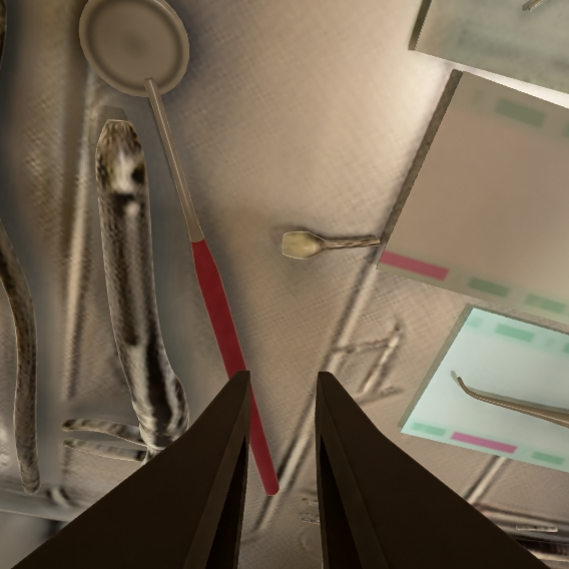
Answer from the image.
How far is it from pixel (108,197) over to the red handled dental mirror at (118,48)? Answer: 30 mm
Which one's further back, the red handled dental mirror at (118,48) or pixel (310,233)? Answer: Pixel (310,233)
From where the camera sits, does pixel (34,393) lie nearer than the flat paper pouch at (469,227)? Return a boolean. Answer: False
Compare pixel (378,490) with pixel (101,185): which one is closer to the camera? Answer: Pixel (378,490)
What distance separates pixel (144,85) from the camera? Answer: 106 mm
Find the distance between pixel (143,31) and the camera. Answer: 98 mm
